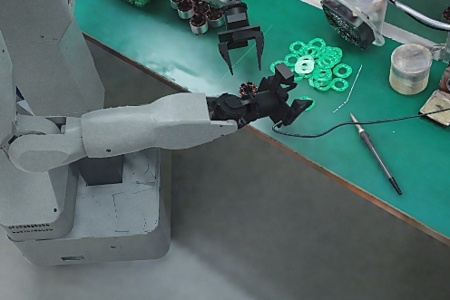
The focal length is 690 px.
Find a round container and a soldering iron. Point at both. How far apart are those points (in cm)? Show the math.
Round container: at (406, 62), depth: about 158.7 cm
Soldering iron: at (383, 166), depth: about 150.7 cm
Difference across the image: about 25.0 cm
Depth difference = 158.7 - 150.7 = 8.0 cm
Total distance = sqrt(difference across the image^2 + depth difference^2) = sqrt(25.0^2 + 8.0^2) = 26.2 cm
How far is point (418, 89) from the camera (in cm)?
159.4
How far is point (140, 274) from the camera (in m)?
2.30
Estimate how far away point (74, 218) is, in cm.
218.1
